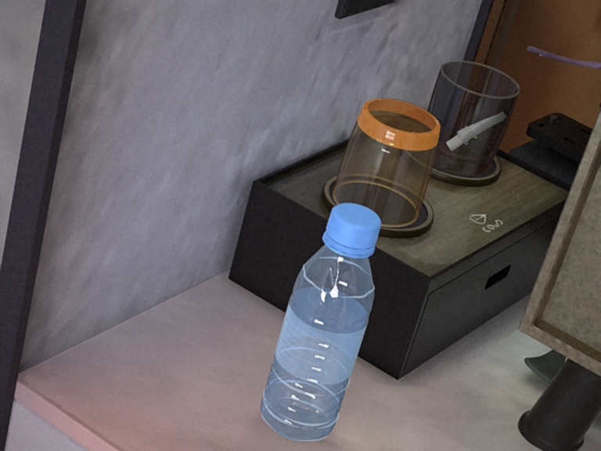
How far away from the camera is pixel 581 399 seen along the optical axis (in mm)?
1106

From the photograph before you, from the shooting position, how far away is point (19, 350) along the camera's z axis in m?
1.036

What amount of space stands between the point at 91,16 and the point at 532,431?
465mm

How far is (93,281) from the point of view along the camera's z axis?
1.087m

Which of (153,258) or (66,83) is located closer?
(66,83)

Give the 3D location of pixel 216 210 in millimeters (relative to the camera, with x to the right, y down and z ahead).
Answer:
(-67, -12, 1188)

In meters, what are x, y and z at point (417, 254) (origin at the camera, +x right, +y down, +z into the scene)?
(0.091, 0.023, 1.163)

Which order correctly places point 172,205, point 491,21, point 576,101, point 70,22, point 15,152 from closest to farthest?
point 70,22 → point 15,152 → point 172,205 → point 491,21 → point 576,101

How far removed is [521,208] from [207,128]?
0.309 m

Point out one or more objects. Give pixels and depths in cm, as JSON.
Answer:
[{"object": "clear water bottle", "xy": [300, 406], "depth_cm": 104.7}, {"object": "amber glass", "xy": [391, 149], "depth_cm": 115.0}, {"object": "tinted glass container", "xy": [477, 134], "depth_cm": 127.2}, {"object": "round coaster", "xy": [404, 232], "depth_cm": 117.6}]

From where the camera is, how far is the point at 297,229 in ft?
3.879

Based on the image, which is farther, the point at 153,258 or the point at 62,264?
the point at 153,258

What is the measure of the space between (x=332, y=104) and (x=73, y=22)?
0.391 metres

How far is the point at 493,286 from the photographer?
124.6cm

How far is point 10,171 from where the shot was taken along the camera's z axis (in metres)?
0.997

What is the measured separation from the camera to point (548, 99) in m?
2.050

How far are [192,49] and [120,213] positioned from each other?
128mm

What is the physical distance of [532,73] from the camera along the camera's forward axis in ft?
6.430
